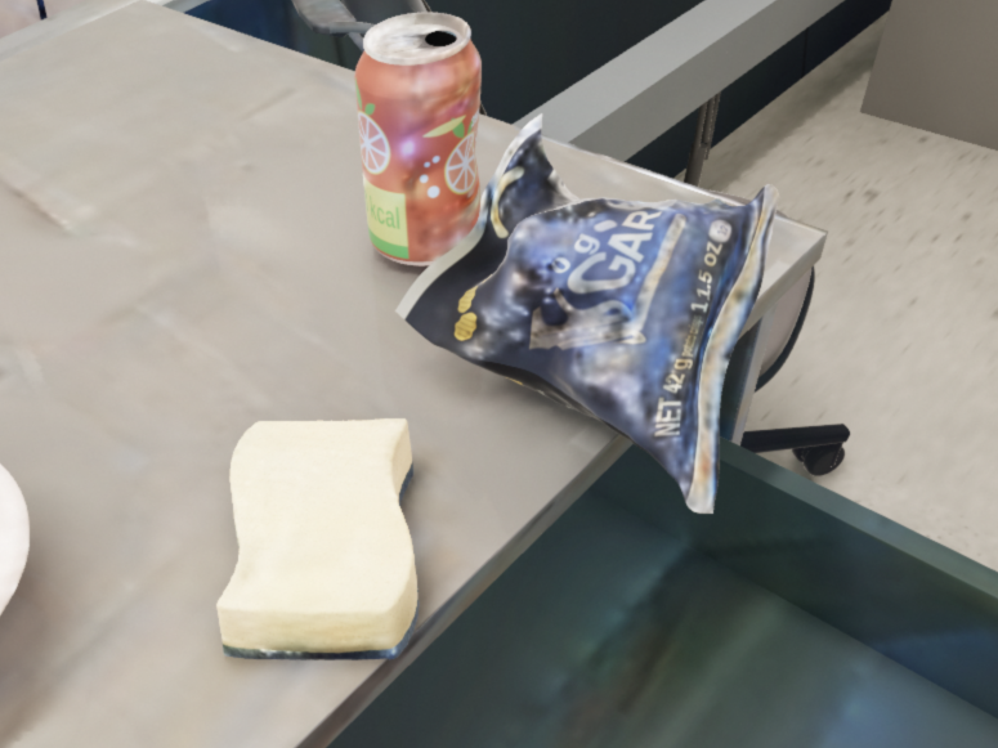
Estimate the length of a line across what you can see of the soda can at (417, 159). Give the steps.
Real span ≈ 12.9 cm
Endpoints: (417, 12), (417, 264)
Span in the image = 264 - 12 = 252 px
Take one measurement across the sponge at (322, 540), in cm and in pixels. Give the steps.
Real span ≈ 6.9 cm
Endpoints: (238, 542), (410, 538)
Span in the image = √((410 - 238)² + (542 - 538)²) = 172 px
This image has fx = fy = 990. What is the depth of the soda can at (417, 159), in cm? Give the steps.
Depth = focal length · real span / span in the image = 990 · 12.9 / 252 = 50.7 cm
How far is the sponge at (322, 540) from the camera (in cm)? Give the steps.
Depth = focal length · real span / span in the image = 990 · 6.9 / 172 = 39.7 cm
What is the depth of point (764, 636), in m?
0.649
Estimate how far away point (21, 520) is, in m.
0.391
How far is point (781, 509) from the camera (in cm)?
62.2
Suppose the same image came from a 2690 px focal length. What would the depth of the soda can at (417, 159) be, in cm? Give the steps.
Depth = focal length · real span / span in the image = 2690 · 12.9 / 252 = 137.7 cm
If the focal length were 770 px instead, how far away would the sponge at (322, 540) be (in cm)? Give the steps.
Depth = focal length · real span / span in the image = 770 · 6.9 / 172 = 30.9 cm
